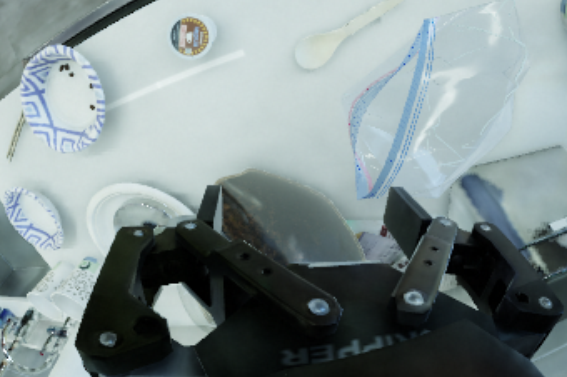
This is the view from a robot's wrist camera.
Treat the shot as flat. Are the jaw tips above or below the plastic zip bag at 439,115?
below
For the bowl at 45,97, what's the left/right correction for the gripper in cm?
left by 33.0
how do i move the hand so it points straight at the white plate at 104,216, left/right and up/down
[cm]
left by 27.4, down by 18.6
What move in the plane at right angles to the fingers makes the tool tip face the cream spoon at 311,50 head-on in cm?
right by 4.0, up by 7.4
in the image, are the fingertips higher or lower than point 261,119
lower
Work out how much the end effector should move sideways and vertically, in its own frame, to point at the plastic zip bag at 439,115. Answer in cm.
right by 15.5, up by 2.4
